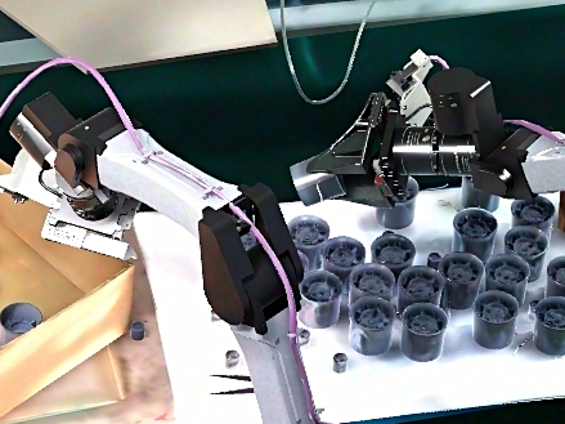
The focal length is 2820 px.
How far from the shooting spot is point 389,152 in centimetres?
329.5

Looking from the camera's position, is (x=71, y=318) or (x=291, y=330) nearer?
(x=291, y=330)

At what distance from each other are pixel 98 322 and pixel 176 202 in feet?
1.42

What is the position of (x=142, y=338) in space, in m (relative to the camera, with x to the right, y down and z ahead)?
(-0.172, 0.155, 3.470)

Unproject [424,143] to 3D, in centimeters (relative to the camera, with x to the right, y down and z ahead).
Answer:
(16.5, -8.0, 329.2)

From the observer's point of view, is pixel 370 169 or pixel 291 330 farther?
pixel 370 169

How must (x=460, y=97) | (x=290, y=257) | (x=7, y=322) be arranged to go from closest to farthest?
(x=290, y=257)
(x=460, y=97)
(x=7, y=322)

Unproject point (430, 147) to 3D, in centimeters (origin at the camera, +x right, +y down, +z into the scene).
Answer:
(17.3, -7.5, 328.8)

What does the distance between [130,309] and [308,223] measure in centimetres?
27.1

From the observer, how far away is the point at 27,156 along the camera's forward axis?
328.1 centimetres

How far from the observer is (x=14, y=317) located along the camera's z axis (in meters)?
3.44

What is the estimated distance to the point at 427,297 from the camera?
3476 mm

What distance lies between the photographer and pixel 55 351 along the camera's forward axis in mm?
3384

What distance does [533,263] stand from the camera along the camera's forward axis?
3.55 m

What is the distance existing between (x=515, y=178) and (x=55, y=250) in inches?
25.10

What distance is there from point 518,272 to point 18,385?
0.64 metres

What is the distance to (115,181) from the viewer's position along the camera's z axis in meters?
3.09

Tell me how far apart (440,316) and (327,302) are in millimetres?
140

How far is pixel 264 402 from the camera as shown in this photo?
3.08 m

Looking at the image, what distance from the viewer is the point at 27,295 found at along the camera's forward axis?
11.519 ft

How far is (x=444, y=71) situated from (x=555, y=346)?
41.1 centimetres

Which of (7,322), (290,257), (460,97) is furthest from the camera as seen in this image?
(7,322)

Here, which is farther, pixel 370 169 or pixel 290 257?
pixel 370 169
